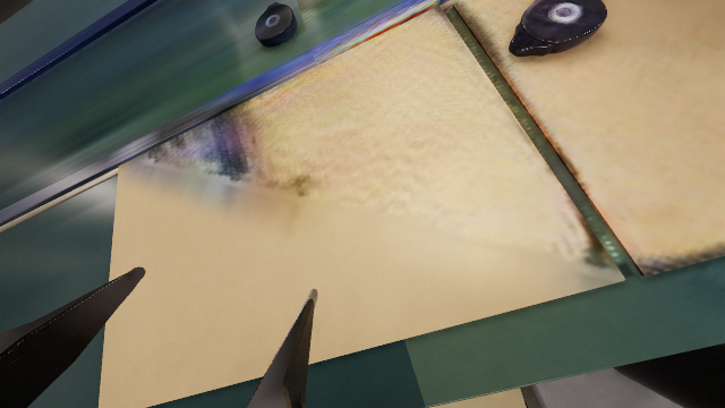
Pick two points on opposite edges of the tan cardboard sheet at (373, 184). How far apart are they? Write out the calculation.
True span ≈ 56.1 cm
Edge pixels: (111, 254), (533, 143)
Span in pixels = √((533 − 111)² + (254 − 143)²) = 436 px
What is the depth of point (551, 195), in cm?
20.9
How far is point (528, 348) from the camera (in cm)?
18.8
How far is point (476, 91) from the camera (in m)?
0.256
